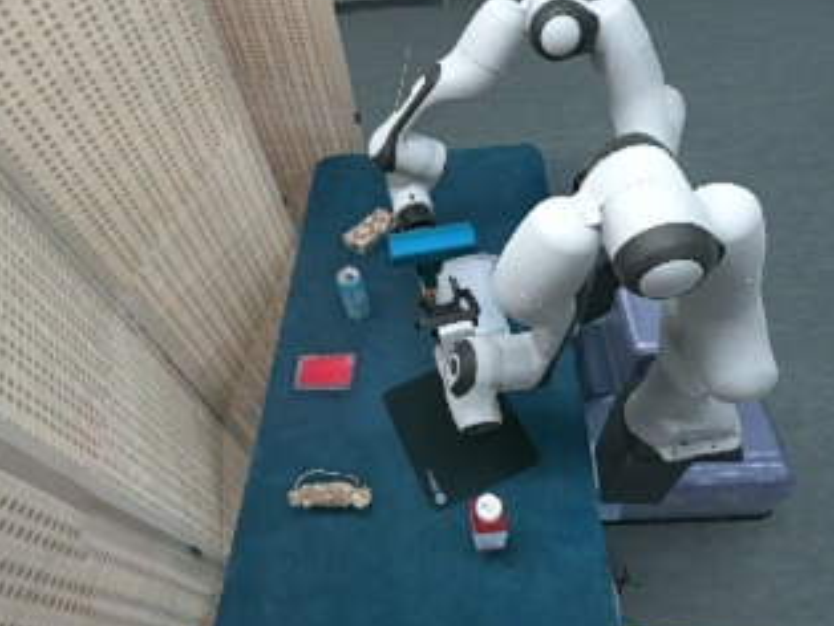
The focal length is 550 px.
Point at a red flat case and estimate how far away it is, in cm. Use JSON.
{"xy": [314, 377], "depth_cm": 126.3}
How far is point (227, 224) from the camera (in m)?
1.325
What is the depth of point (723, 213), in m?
0.634
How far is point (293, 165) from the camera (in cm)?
184.7
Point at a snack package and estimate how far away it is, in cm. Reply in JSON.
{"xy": [383, 221], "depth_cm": 151.5}
